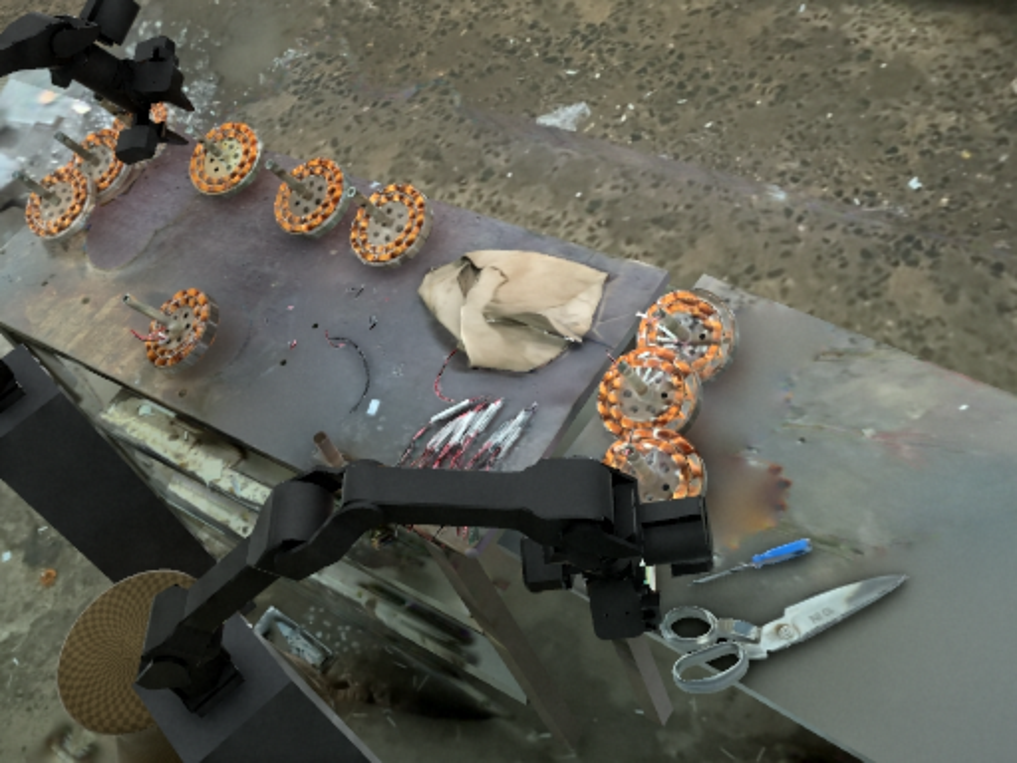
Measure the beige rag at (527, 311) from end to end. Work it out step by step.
True size ~ 21.8 cm
Edges: (427, 305), (591, 316)
Size in pixels = sqrt((591 - 427)**2 + (316 - 305)**2) = 164 px
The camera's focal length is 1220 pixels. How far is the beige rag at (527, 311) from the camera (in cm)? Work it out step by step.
Distance from the camera = focal length * true size / size in pixels = 1220 * 21.8 / 164 = 162.2 cm
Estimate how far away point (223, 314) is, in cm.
170.7
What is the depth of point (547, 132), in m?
3.17
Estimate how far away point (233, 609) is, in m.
1.18
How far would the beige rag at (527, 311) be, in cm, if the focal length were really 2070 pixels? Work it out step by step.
Distance from the camera = focal length * true size / size in pixels = 2070 * 21.8 / 164 = 275.2 cm
